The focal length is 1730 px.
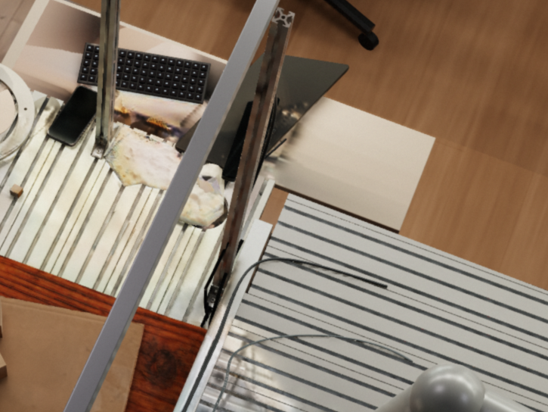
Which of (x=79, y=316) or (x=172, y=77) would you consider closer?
(x=79, y=316)

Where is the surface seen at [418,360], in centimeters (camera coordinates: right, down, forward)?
(29.5, 31.5, 354.0)

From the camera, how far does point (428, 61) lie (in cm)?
485.8

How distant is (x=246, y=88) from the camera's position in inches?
152.62

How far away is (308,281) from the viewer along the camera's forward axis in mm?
3600

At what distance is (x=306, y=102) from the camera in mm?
3873

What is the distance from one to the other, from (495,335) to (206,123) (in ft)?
3.91

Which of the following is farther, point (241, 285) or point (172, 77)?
point (172, 77)

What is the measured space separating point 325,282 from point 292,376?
222 millimetres

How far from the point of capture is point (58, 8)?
396.3 centimetres

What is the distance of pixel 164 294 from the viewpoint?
11.926ft

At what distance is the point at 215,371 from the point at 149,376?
0.493ft

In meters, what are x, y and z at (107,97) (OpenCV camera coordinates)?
(-0.347, -0.226, 3.601)

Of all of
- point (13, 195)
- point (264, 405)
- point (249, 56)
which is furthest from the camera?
point (13, 195)

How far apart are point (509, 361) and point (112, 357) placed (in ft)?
4.42

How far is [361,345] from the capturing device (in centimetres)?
355.5

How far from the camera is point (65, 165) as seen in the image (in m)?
3.76
